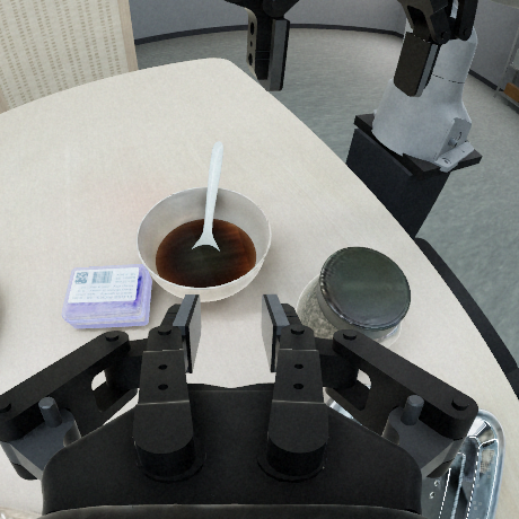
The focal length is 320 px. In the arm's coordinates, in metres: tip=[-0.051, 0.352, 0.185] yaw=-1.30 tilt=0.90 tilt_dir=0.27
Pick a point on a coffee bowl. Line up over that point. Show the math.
Coffee bowl: at (221, 276)
Where the gripper would land: (232, 383)
Error right in the image ≈ -0.009 m
Error up in the image ≈ 0.092 m
Image right, in the arm's axes = (cos(yaw), sin(yaw)) = (cos(-1.30), sin(-1.30)) = (0.267, -0.964)
Image up, in the arm's axes = (-sin(yaw), cos(yaw)) = (0.964, 0.267)
Move = error right × image right + error up × image up = -0.009 × (0.267, -0.964) + 0.092 × (0.964, 0.267) = (0.086, 0.033) m
Target = tip + move = (-0.051, 0.352) + (0.086, 0.033) = (0.035, 0.385) m
Distance to move = √(0.086² + 0.033²) = 0.092 m
Lined up before the move (within 0.02 m)? 0.092 ≥ 0.02, so no
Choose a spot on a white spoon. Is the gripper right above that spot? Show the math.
White spoon: at (218, 152)
Where the gripper would land: (232, 383)
Error right in the image ≈ -0.012 m
Error up in the image ≈ 0.203 m
Image right, in the arm's axes = (cos(yaw), sin(yaw)) = (cos(-1.30), sin(-1.30)) = (0.267, -0.964)
Image up, in the arm's axes = (-sin(yaw), cos(yaw)) = (0.964, 0.267)
Move = error right × image right + error up × image up = -0.012 × (0.267, -0.964) + 0.203 × (0.964, 0.267) = (0.192, 0.066) m
Target = tip + move = (-0.051, 0.352) + (0.192, 0.066) = (0.141, 0.418) m
Distance to move = √(0.192² + 0.066²) = 0.203 m
Lined up (within 0.02 m)? 0.203 ≥ 0.02, so no
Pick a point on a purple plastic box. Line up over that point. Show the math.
Purple plastic box: at (100, 286)
Where the gripper would land: (232, 383)
Error right in the image ≈ -0.117 m
Error up in the image ≈ 0.075 m
Image right, in the arm's axes = (cos(yaw), sin(yaw)) = (cos(-1.30), sin(-1.30)) = (0.267, -0.964)
Image up, in the arm's axes = (-sin(yaw), cos(yaw)) = (0.964, 0.267)
Move = error right × image right + error up × image up = -0.117 × (0.267, -0.964) + 0.075 × (0.964, 0.267) = (0.041, 0.133) m
Target = tip + move = (-0.051, 0.352) + (0.041, 0.133) = (-0.010, 0.485) m
Distance to move = √(0.041² + 0.133²) = 0.139 m
Lined up before the move (within 0.02 m)? 0.139 ≥ 0.02, so no
